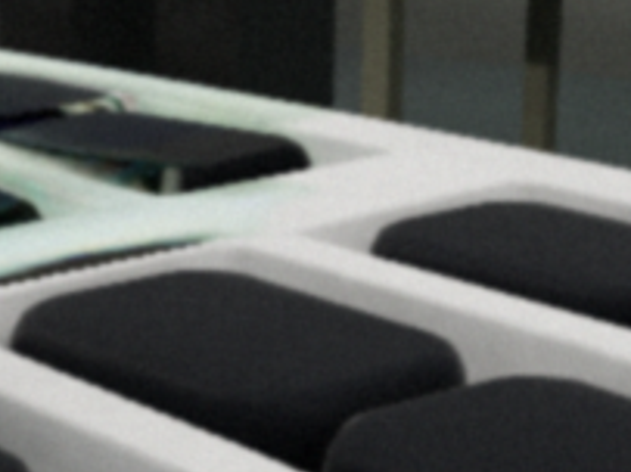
1. I want to know how far pixel (138, 231) is from the camera. Reply in plain English.
It's about 264 mm away.
2. If I'm looking through this camera, how far away is pixel (128, 374)? Reply in plain English.
It's 210 mm away.
3. Pixel (231, 293) — depth? Reply in plain English.
It's about 235 mm away.
4. Is it pixel (526, 458) or pixel (275, 1) that's farther from the camera? Reply in plain English.
Pixel (275, 1) is the more distant one.
